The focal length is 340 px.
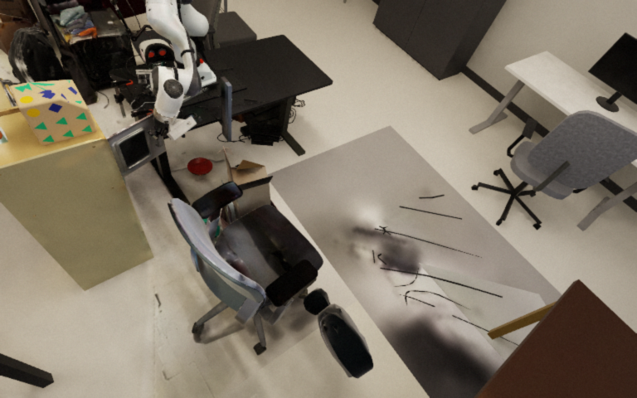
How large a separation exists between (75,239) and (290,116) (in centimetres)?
197.3

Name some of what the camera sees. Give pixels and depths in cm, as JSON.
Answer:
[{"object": "red plate", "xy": [205, 164], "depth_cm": 254.2}, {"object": "folded cloths", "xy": [80, 31], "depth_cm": 239.1}]

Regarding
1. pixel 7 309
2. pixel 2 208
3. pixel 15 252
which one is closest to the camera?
pixel 7 309

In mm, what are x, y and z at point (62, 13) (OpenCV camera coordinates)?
(-1797, -1302, 2391)

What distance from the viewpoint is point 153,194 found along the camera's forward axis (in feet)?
7.65

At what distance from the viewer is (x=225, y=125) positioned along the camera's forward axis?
1875mm

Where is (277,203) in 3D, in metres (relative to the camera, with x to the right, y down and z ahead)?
(-0.302, 0.034, 2.502)

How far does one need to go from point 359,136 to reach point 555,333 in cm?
209.9

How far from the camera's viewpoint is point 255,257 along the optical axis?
66.97 inches

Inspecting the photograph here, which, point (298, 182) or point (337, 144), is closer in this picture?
point (298, 182)

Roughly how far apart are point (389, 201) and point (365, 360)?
1.56m

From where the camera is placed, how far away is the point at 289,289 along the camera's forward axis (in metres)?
1.36

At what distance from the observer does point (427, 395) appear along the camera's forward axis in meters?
1.95

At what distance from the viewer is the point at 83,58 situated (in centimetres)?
264.9

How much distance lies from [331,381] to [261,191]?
112.4 cm

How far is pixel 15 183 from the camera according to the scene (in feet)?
3.88

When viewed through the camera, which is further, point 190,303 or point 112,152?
point 190,303

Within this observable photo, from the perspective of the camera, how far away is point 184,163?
2.53 meters
